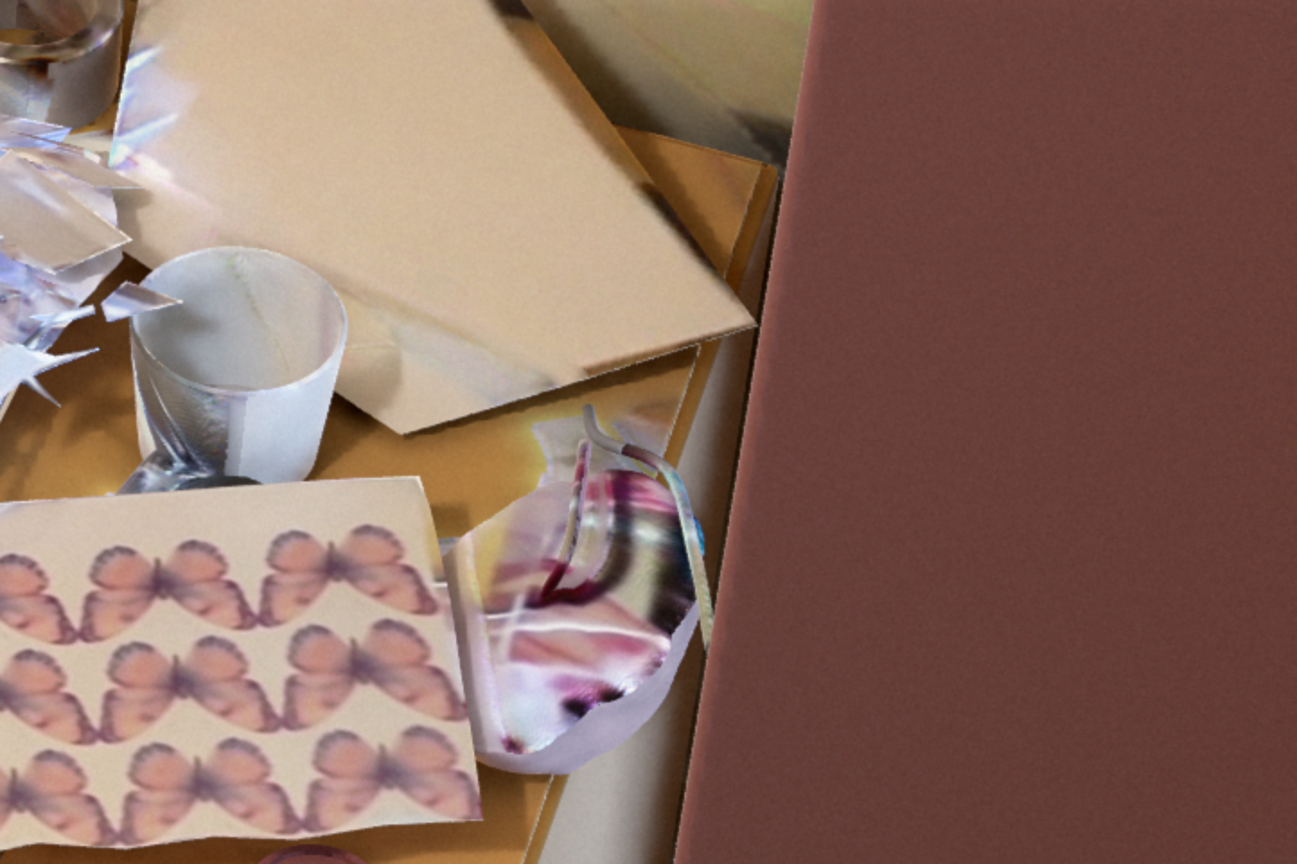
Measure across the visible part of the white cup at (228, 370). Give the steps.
Real size ≈ 8.0 cm
Edges: (207, 471), (255, 248)
Size in pixels = √((255 - 207)² + (471 - 248)²) = 228 px
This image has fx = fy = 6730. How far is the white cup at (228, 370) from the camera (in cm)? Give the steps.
Distance from the camera = focal length × real size / size in pixels = 6730 × 8.0 / 228 = 236.1 cm
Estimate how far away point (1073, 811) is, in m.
1.13
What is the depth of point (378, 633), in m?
2.16
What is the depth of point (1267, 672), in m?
1.11
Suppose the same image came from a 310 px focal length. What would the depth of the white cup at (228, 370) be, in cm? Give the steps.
Distance from the camera = focal length × real size / size in pixels = 310 × 8.0 / 228 = 10.9 cm
